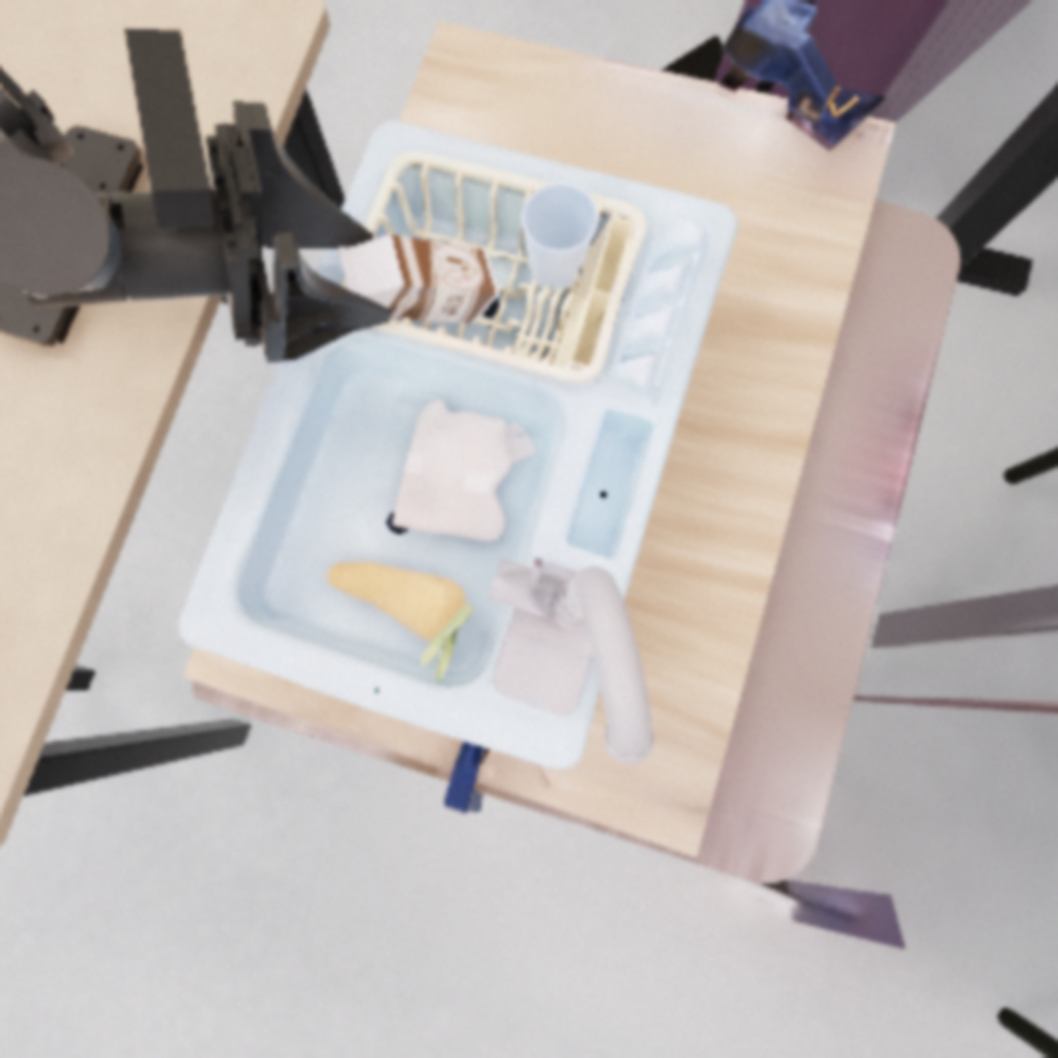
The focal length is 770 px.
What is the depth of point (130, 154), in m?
0.673
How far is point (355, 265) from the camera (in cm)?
50.5
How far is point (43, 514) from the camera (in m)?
0.635
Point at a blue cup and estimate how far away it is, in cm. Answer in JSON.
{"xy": [567, 236], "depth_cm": 53.8}
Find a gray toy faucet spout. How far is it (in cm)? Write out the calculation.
Position in the image: (622, 712)
Edges: (579, 568), (643, 758)
Size in the image = sqrt((643 - 579)**2 + (758 - 568)**2) = 200 px
Actual size ~ 8.5 cm
Distance from the camera = focal length * actual size / size in the image = 770 * 8.5 / 200 = 32.7 cm
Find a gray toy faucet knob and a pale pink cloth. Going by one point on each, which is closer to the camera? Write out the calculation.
Gray toy faucet knob: pixel (522, 580), depth ~ 43.0 cm
Pale pink cloth: pixel (469, 466), depth ~ 54.1 cm
Comparison: 43.0 < 54.1
Closer to the camera: gray toy faucet knob
